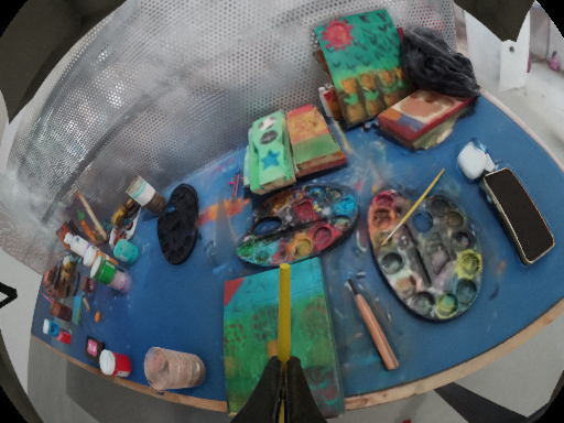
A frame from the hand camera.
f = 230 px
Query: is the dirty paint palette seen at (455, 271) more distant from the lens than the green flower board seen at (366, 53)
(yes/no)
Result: no
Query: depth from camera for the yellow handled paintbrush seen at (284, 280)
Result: 2.6 inches
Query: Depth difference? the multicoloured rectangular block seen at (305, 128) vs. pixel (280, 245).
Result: 3.5 inches
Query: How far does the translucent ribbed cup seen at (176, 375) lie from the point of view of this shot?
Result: 9.3 inches
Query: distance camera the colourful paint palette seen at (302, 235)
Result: 13.9 inches
